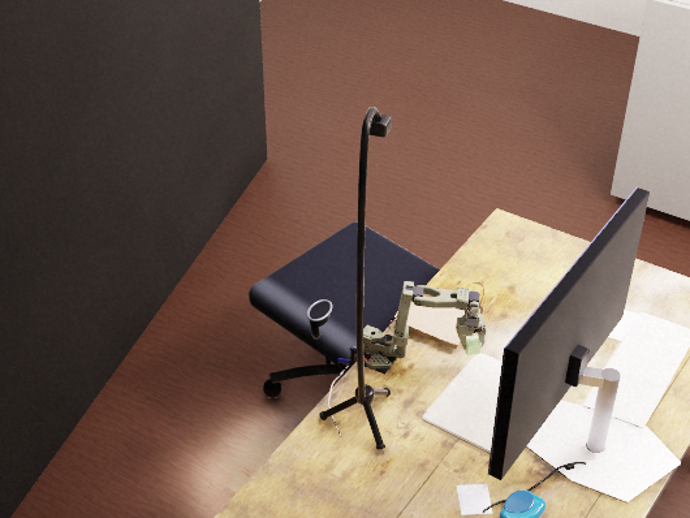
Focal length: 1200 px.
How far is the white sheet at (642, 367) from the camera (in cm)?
288.4
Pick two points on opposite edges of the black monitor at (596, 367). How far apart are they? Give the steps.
True span ~ 64.0 cm
Opposite edges: (581, 485), (616, 211)
Apparent span = sqrt((616 - 581)**2 + (485 - 211)**2) = 276 px
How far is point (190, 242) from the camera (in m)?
4.311
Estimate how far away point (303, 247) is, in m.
4.401
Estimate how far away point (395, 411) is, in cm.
295.8
